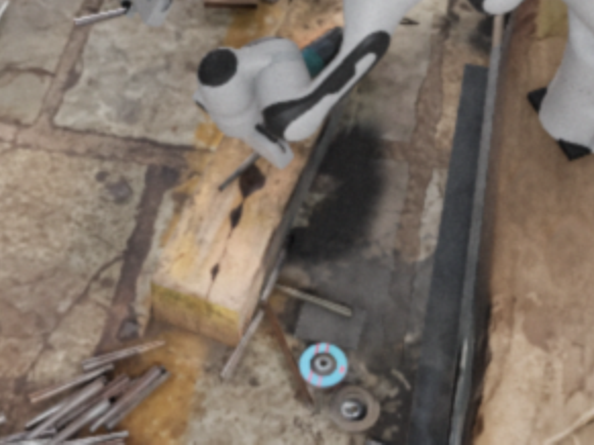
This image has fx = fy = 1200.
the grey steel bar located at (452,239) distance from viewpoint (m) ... 2.32
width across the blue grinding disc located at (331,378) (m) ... 0.08
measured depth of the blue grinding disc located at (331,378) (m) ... 2.12
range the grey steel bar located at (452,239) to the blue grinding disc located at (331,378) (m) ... 0.38
